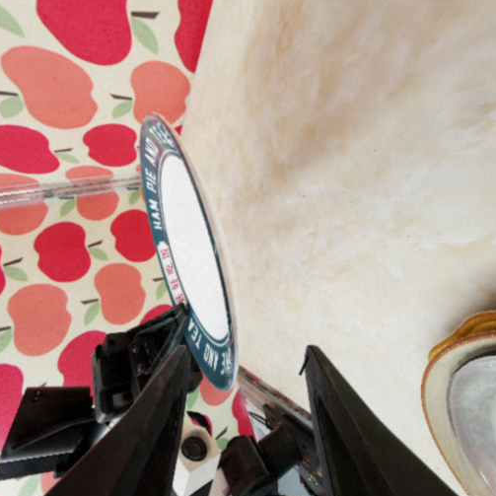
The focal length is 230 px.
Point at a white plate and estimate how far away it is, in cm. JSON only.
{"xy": [176, 177], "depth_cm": 15.6}
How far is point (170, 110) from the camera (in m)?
0.57
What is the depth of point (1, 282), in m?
0.60
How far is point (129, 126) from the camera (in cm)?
58.3
